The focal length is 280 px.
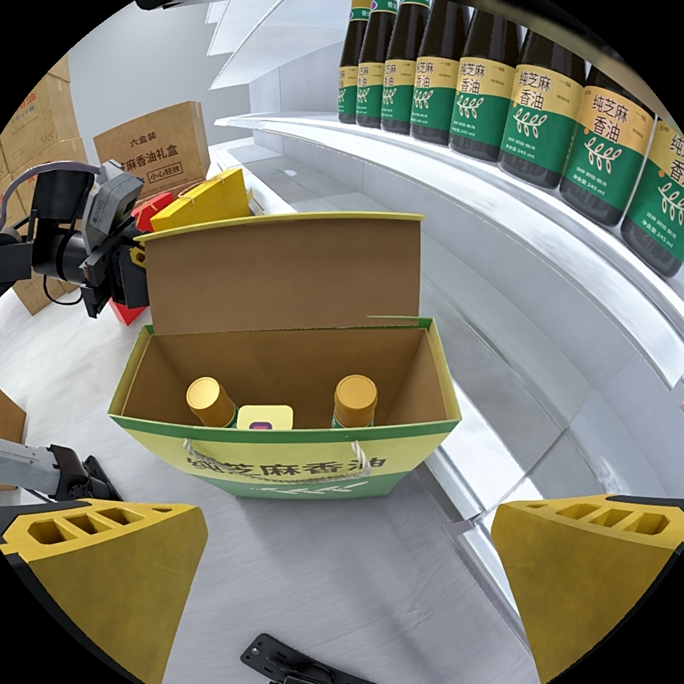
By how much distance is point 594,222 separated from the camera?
136 mm

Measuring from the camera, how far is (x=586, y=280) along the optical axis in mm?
126

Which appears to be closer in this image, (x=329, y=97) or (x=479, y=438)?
(x=479, y=438)

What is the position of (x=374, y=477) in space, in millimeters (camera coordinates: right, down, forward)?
(36, 152, 281)

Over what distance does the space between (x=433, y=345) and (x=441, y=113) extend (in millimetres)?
244

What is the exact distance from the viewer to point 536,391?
1.212 feet

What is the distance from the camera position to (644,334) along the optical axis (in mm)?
94

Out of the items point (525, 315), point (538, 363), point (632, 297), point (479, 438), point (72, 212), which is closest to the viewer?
point (632, 297)

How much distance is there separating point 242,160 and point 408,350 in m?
1.706

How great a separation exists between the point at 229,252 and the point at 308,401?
7.40 inches

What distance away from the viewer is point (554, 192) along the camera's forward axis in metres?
0.172

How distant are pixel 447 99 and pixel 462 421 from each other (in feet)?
1.294

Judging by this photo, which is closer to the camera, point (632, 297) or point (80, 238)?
point (632, 297)

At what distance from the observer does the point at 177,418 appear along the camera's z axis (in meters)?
0.248

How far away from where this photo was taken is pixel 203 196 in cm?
58.4

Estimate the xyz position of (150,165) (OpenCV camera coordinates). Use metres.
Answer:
(-0.544, -0.500, 0.535)

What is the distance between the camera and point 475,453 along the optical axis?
31.3 cm
